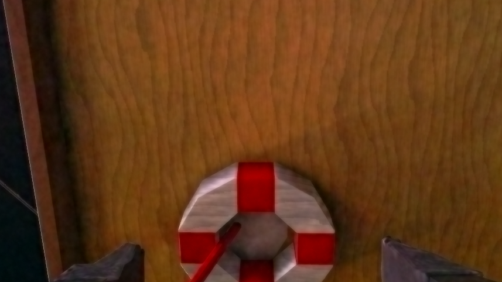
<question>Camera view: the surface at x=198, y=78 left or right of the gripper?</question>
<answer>Left.</answer>
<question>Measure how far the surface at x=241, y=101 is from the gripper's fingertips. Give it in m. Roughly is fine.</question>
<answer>Approximately 0.05 m.</answer>
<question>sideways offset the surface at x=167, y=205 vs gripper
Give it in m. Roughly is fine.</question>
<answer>0.03 m to the left.</answer>
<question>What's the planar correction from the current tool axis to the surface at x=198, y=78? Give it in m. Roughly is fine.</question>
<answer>0.02 m to the left, 0.05 m up.</answer>
